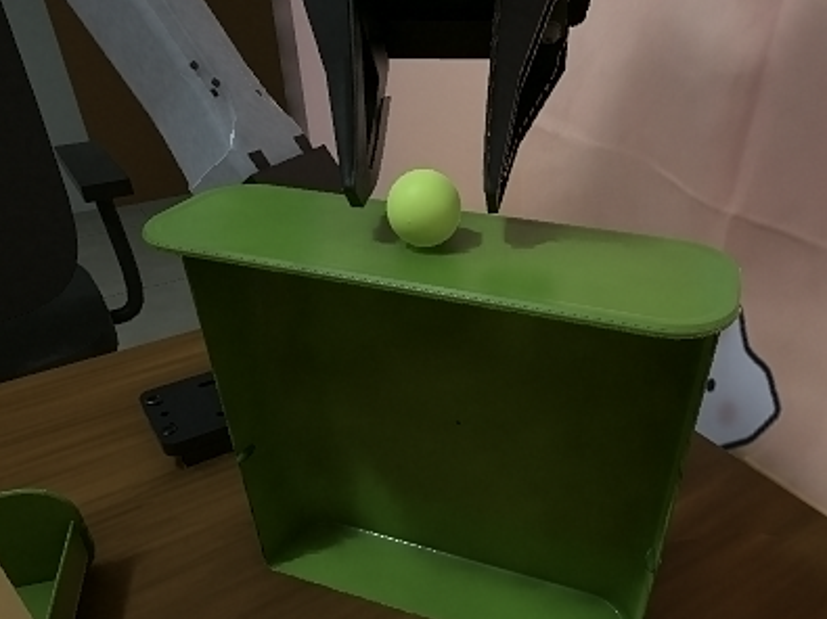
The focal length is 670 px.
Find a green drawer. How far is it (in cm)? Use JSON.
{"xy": [507, 500], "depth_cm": 32.5}
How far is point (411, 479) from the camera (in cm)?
34.0
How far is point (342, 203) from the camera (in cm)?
25.5
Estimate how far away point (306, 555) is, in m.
0.37
